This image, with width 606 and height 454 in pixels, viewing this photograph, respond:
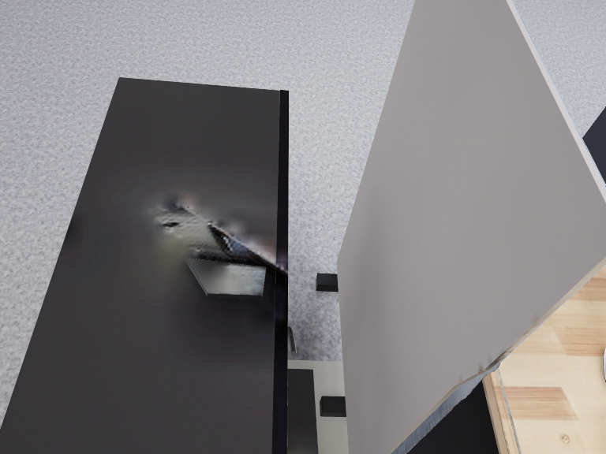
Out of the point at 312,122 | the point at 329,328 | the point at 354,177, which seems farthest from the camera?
the point at 312,122

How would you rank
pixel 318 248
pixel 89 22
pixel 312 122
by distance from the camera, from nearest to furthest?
pixel 318 248 < pixel 312 122 < pixel 89 22

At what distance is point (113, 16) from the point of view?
5.202ft

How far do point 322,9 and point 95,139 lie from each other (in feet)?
3.066

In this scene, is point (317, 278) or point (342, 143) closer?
point (317, 278)

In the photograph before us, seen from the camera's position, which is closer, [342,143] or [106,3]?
[342,143]

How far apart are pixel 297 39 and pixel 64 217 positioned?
93.1cm

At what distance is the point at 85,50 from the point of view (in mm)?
1465

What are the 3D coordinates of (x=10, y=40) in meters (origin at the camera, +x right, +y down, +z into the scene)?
(-0.846, -0.540, 1.455)

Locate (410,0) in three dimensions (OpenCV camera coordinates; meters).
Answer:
(0.398, -0.838, 1.857)

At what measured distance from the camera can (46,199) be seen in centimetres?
112.9

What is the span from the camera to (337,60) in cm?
157.7

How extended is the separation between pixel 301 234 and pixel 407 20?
3.395 feet

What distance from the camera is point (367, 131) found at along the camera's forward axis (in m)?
1.390

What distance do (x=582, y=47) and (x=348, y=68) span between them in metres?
0.900

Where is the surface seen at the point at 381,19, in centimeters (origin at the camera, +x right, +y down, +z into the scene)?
(27.4, -72.6, 175.4)

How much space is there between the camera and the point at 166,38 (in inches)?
60.88

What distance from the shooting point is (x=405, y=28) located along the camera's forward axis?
1734 millimetres

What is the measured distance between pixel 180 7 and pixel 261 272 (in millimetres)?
1474

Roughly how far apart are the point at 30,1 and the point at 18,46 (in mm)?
241

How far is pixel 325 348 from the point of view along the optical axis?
98.7 centimetres

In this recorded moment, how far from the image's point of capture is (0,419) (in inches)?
33.26

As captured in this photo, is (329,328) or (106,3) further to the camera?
(106,3)
